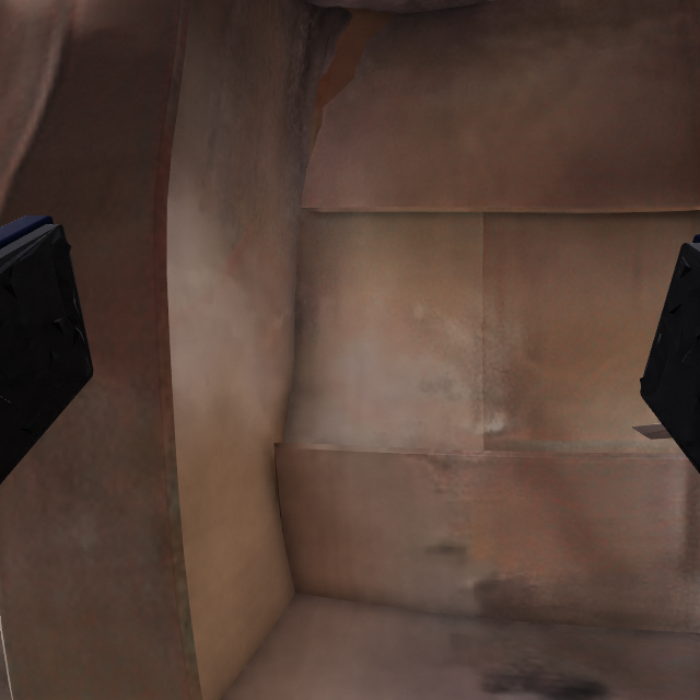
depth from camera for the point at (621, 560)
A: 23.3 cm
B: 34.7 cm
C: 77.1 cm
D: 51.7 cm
B: 34.7 cm

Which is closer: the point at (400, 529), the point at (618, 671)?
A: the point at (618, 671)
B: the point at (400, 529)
A: the point at (618, 671)

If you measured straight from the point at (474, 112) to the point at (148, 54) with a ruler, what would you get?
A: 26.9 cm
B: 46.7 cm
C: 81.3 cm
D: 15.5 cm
A: 26.9 cm

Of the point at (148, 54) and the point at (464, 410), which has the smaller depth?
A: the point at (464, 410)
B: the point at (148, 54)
B: the point at (148, 54)

